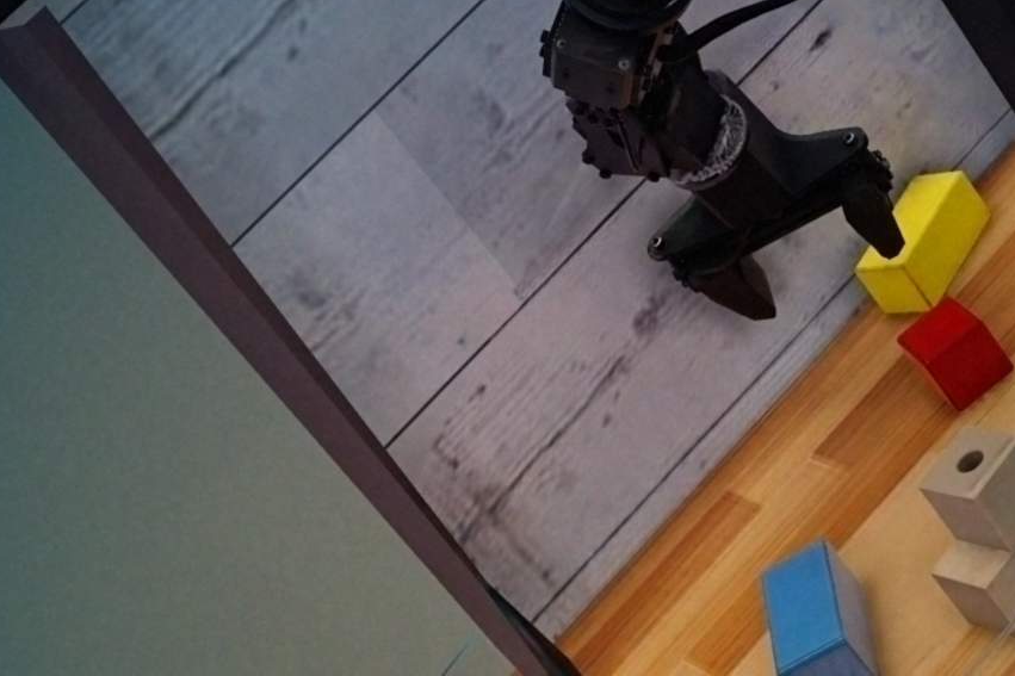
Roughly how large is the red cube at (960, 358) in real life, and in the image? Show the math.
True size ≈ 4.0 cm
Opposite edges: (925, 314), (986, 391)
Size in the image = √((986 - 925)² + (391 - 314)²) = 98 px
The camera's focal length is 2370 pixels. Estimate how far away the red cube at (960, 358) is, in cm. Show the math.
Depth = focal length × true size / size in the image = 2370 × 4.0 / 98 = 96.7 cm
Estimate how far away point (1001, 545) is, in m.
0.82
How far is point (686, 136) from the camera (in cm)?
89.3
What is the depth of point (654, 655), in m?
0.95
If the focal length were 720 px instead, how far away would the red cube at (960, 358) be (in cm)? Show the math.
Depth = focal length × true size / size in the image = 720 × 4.0 / 98 = 29.4 cm
